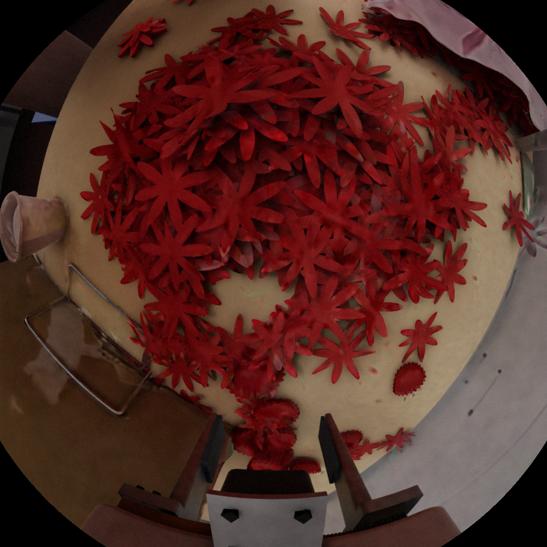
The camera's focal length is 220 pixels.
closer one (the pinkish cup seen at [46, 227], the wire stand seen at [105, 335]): The pinkish cup.
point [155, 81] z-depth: 129 millimeters.
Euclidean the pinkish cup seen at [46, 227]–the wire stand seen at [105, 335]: 135 millimeters.
